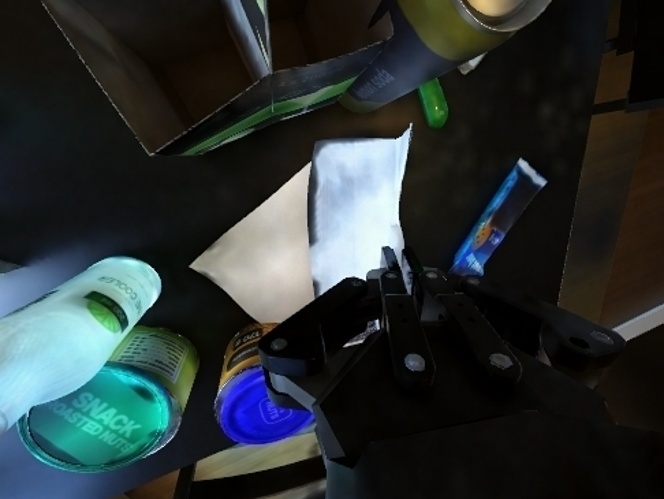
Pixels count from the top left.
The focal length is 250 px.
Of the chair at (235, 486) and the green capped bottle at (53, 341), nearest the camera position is the green capped bottle.
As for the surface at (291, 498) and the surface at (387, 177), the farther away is the surface at (291, 498).
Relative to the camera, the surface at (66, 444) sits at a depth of 17.6 cm.
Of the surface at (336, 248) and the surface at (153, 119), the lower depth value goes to the surface at (153, 119).
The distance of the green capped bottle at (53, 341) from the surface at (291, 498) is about 198.2 cm.
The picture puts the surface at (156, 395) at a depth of 18.3 cm.
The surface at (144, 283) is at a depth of 20.2 cm.
